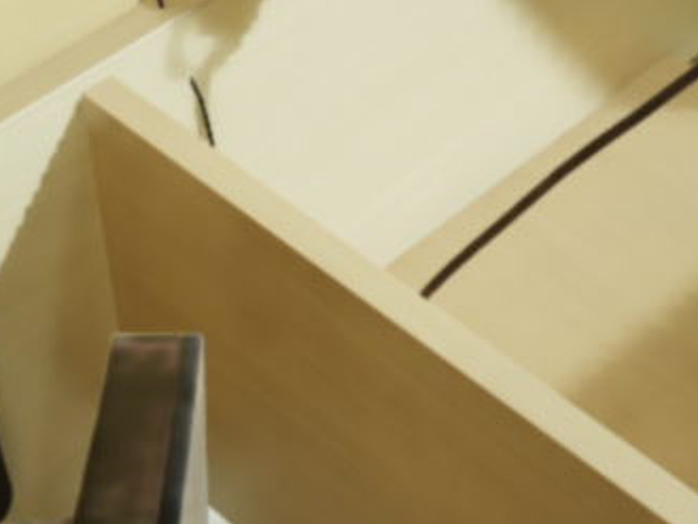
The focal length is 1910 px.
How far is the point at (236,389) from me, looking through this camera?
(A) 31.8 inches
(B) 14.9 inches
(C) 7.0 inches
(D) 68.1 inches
(A)
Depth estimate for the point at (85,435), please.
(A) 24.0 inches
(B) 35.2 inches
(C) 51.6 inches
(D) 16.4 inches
(B)
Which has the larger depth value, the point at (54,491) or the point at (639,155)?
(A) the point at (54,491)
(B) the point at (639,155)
(B)
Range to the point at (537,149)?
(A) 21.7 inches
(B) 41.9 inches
(B)
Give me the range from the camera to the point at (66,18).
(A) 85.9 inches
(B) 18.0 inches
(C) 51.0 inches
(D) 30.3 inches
(D)
